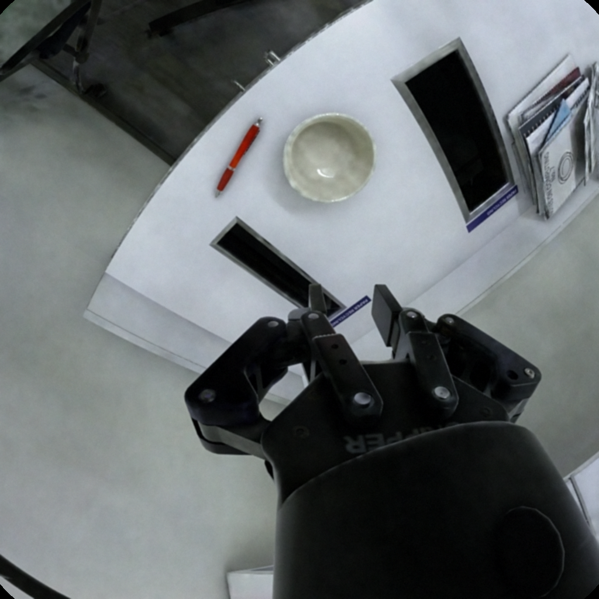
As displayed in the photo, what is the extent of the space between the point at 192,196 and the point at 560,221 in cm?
78.2

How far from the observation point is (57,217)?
16.58 inches

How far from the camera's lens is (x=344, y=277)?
22.53 inches

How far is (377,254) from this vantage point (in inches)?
21.57

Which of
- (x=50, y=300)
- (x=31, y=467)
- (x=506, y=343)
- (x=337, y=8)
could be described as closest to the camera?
(x=31, y=467)

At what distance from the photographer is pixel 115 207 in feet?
1.959

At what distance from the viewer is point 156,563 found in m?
0.225

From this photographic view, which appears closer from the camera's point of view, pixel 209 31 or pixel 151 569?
pixel 151 569

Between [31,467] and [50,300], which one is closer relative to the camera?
[31,467]

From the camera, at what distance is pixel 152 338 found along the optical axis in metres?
0.462

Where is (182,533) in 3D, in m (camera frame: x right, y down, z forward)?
(-0.167, 0.335, 0.286)

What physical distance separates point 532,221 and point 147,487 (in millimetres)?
927

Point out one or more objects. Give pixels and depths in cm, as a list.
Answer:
- red magazine [542, 98]: 32.2 cm
- red pen [243, 146]: 35.5 cm
- cream bowl [338, 140]: 37.5 cm
- office chair [98, 87]: 71.2 cm

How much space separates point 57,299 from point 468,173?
3.284ft

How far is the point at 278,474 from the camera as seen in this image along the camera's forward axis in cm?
6.4

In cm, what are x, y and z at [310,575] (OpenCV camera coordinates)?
(0.2, 4.5, 3.1)

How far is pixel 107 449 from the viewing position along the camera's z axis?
0.292m

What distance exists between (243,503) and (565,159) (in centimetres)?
92.8
